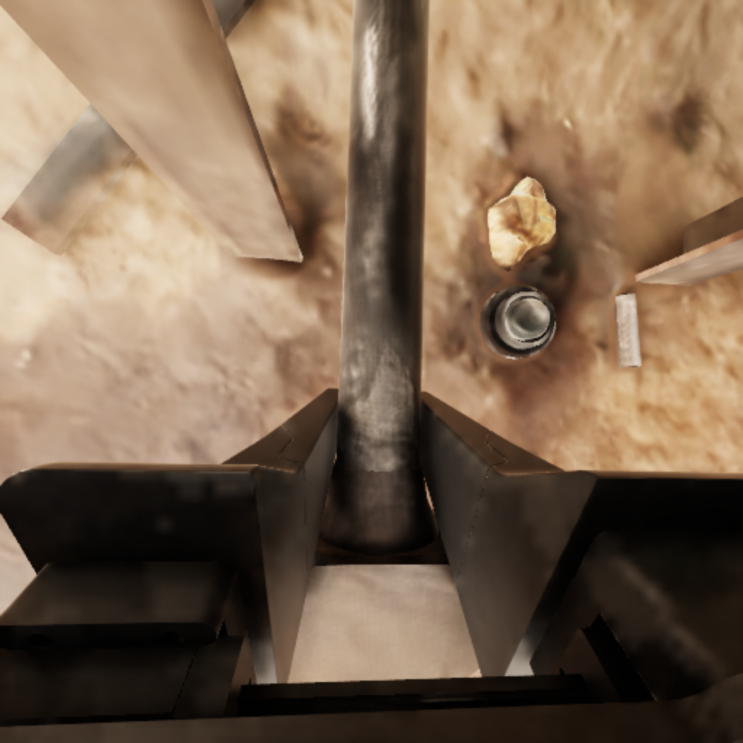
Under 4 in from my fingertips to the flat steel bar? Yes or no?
no

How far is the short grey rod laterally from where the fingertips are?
right: 6.1 in

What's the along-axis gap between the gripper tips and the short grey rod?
2.8 in

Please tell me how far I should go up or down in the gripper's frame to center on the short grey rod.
up: 0.3 in

